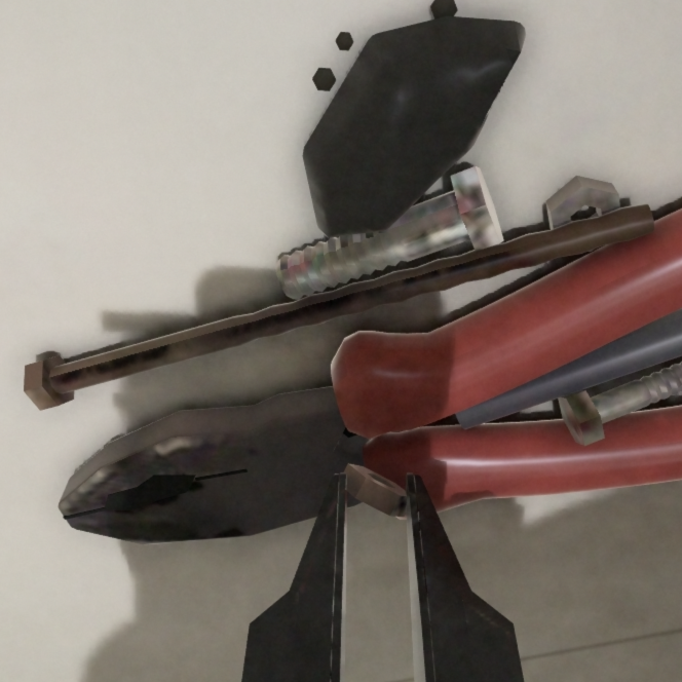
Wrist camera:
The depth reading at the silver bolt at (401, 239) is 109 mm.
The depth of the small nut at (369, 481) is 121 mm.
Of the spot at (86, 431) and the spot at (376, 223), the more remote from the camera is the spot at (86, 431).
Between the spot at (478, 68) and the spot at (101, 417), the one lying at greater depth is the spot at (101, 417).
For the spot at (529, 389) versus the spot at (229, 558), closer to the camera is the spot at (529, 389).
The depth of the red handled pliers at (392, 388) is 122 mm.
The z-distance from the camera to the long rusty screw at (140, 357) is 127 mm.
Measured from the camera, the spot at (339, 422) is 133 mm away.
